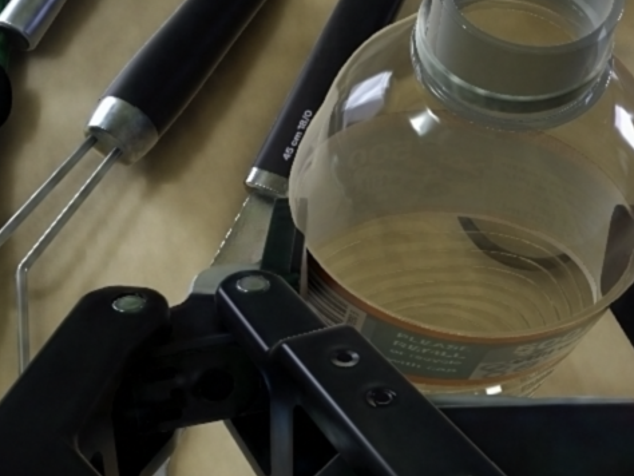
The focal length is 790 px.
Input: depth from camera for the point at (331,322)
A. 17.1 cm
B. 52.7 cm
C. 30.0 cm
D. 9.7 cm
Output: A
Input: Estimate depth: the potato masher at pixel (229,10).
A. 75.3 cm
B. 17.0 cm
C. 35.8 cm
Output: C
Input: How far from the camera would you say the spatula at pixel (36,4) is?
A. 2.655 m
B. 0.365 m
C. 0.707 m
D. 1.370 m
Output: B
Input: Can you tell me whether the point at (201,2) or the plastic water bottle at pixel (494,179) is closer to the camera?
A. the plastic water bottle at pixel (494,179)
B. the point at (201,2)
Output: A
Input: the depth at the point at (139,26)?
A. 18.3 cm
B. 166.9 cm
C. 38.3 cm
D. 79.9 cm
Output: C
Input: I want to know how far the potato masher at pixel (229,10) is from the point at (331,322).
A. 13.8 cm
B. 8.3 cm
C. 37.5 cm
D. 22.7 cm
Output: D
